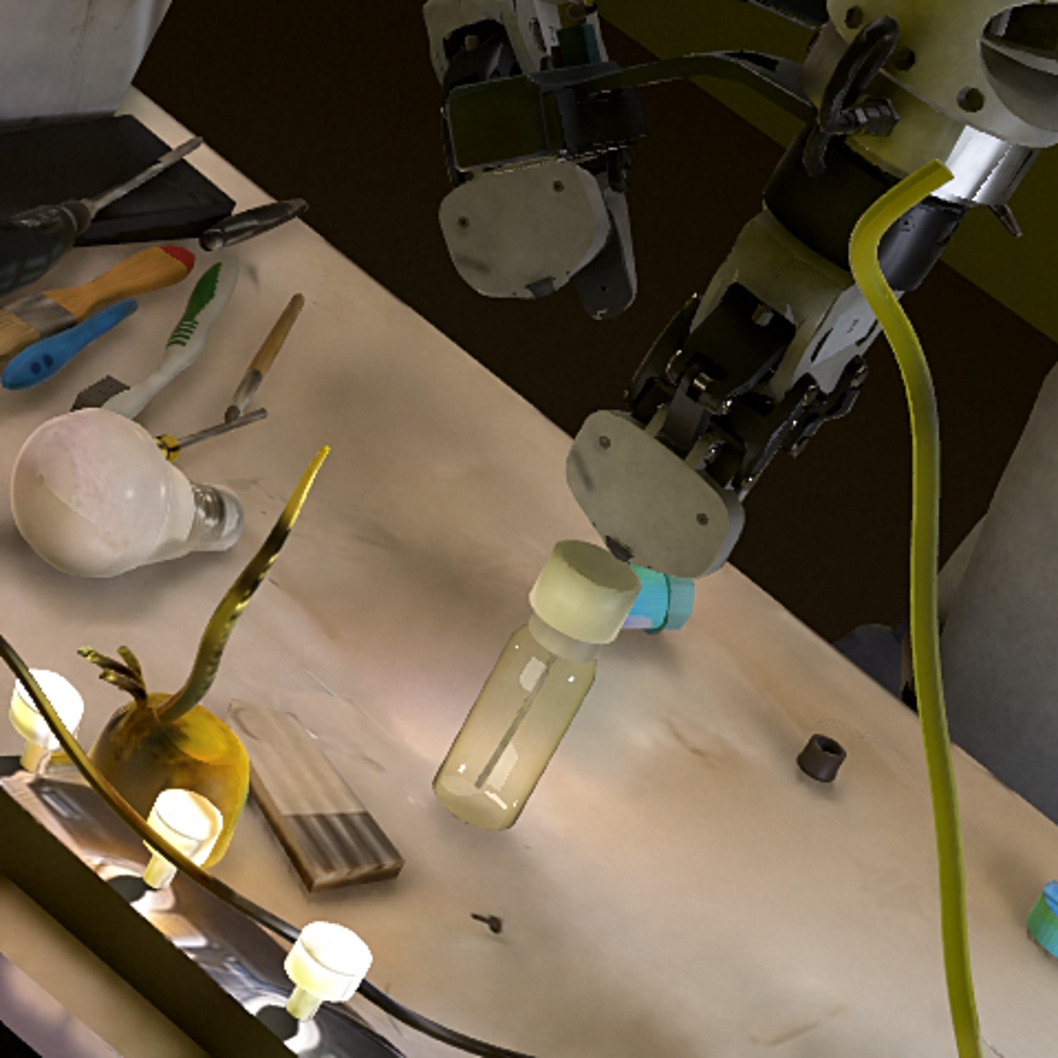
Q1. Looking at this photo, what's the depth of the white led bulb? (Unit: cm) A rough figure will do. Answer in JSON.
A1. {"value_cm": 116}

Q2. Quick check: width of the white led bulb? (Unit: cm) A rough figure will do. Answer in JSON.
A2. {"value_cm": 5}

